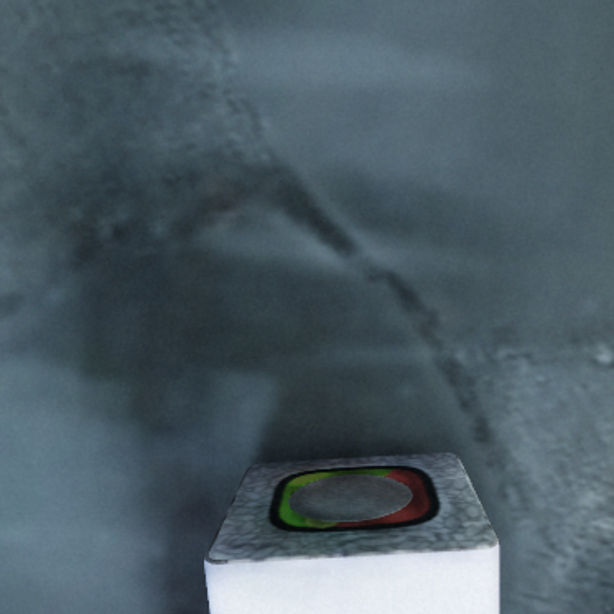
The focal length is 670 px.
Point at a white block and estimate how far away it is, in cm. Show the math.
Location: (410, 537)
Edge pixels: (207, 588), (498, 573)
Size in pixels = √((498 - 207)² + (588 - 573)²) = 291 px
True size ≈ 3.6 cm
Depth = focal length × true size / size in pixels = 670 × 3.6 / 291 = 8.3 cm
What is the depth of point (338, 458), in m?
0.12
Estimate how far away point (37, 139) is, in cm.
10.4
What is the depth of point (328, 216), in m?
0.11
